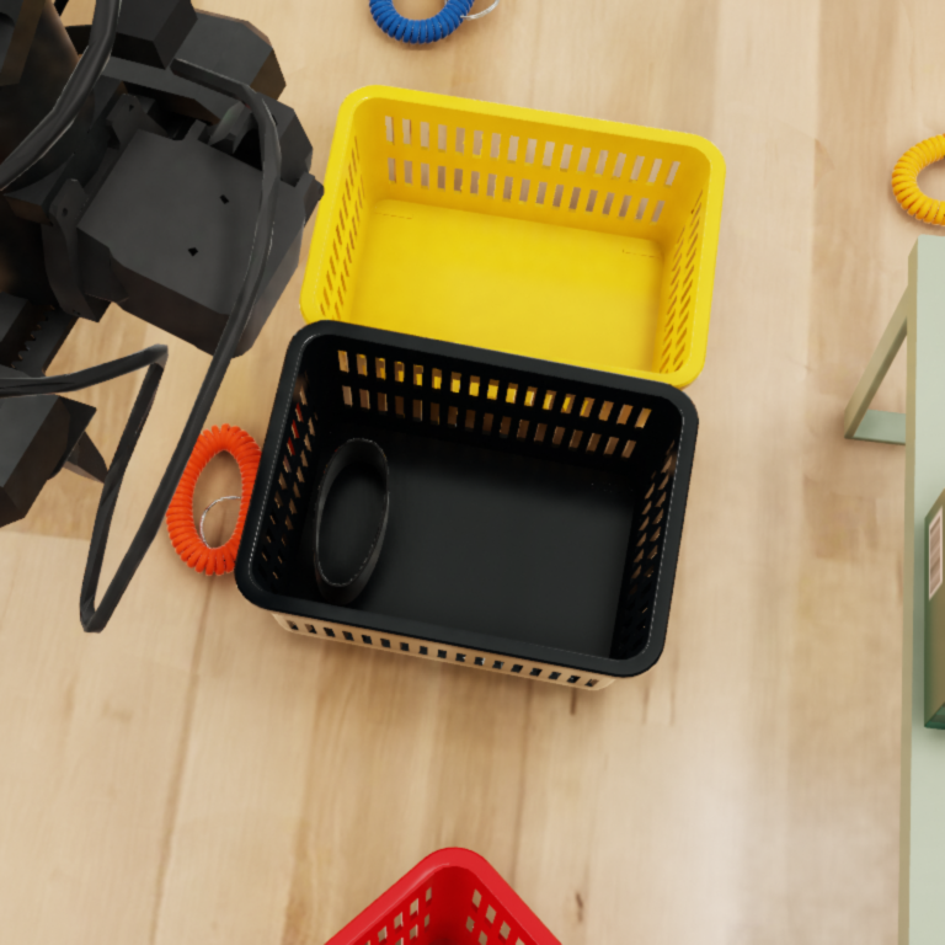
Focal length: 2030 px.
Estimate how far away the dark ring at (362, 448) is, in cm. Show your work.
Physical size ≈ 6.4 cm
Edges: (338, 604), (361, 439)
Size in pixels = √((361 - 338)² + (604 - 439)²) = 167 px
Depth = focal length · physical size / size in pixels = 2030 · 6.4 / 167 = 77.8 cm
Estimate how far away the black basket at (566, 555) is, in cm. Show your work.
Physical size ≈ 15.2 cm
Edges: (258, 466), (680, 546)
Size in pixels = √((680 - 258)² + (546 - 466)²) = 430 px
Depth = focal length · physical size / size in pixels = 2030 · 15.2 / 430 = 71.8 cm
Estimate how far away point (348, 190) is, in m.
0.799
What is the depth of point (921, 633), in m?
0.638
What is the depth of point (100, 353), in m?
0.809
